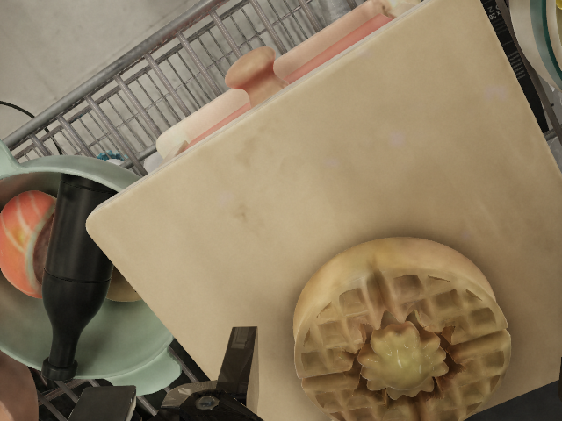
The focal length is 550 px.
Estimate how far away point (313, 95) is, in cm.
17.3
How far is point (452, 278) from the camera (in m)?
0.172
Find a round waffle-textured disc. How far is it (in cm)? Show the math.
Location: (401, 354)
Endpoints: (293, 328), (505, 328)
Size in pixels = 505 − 293 = 212 px
True size ≈ 6.8 cm
Depth = focal length × true size / size in pixels = 550 × 6.8 / 212 = 17.6 cm
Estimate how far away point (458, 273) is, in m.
0.174
